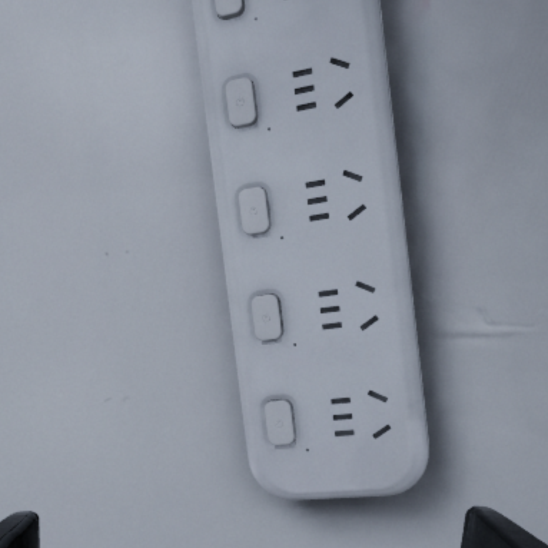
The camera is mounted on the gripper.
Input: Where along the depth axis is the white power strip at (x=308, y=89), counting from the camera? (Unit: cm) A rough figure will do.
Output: 27 centimetres
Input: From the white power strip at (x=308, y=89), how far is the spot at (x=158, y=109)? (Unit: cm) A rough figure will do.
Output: 8 centimetres
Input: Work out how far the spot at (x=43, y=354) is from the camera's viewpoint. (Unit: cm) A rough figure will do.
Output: 32 centimetres
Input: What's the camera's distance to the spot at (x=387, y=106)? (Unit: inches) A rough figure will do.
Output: 10 inches
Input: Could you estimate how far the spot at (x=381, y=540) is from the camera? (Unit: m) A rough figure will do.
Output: 0.28 metres
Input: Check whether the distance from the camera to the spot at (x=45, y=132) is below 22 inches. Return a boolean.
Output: true
